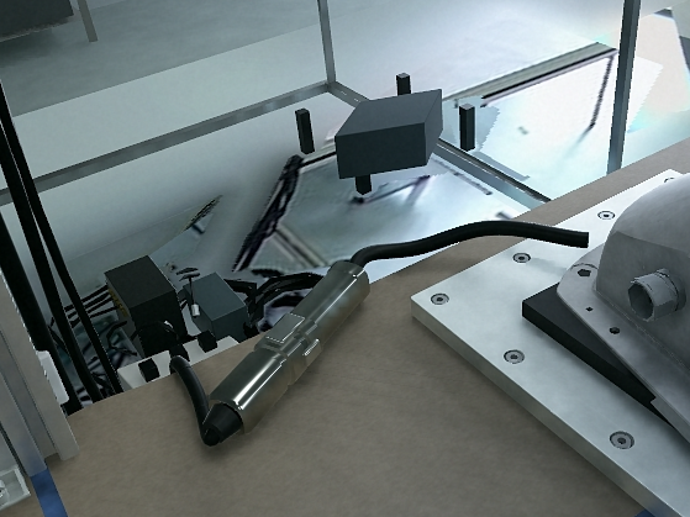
what is distance of the coupling seen at (233, 412) to the camera
Measure in cm.

Roughly 43.4 cm

what depth is pixel (59, 309) at
Measure in cm.

Roughly 44.9 cm

Looking at this photo, what's the depth of pixel (427, 341) in cm?

Roughly 49.8 cm

How far into the scene is pixel (203, 392), counting from the camera in cm?

Roughly 46.9 cm

What's the z-distance of pixel (345, 504) from the camera in cm?

Roughly 40.4 cm

